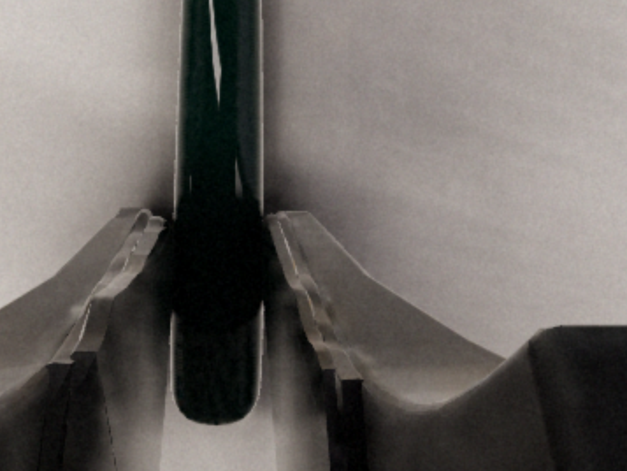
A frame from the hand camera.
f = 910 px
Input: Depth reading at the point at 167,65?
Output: That's 14.1 centimeters.
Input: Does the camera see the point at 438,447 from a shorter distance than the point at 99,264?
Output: yes
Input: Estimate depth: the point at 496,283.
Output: About 16.5 centimeters.
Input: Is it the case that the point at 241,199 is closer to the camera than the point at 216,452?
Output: yes
